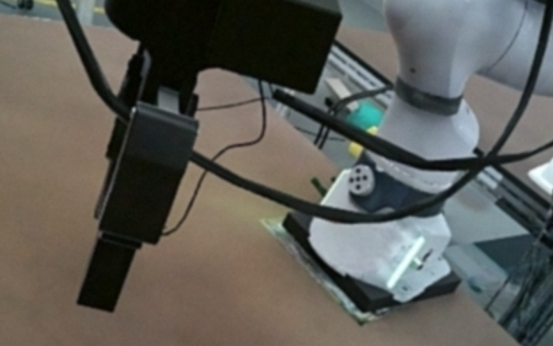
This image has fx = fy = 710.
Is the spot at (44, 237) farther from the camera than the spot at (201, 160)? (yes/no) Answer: yes
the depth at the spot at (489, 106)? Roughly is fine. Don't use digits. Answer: one hundred ninety-eight centimetres
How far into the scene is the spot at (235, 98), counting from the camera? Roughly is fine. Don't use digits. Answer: one hundred twenty-eight centimetres
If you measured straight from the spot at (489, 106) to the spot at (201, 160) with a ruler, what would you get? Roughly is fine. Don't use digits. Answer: one hundred seventy-eight centimetres
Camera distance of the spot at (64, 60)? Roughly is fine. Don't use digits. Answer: one hundred twelve centimetres
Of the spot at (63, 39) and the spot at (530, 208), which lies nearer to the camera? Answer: the spot at (63, 39)
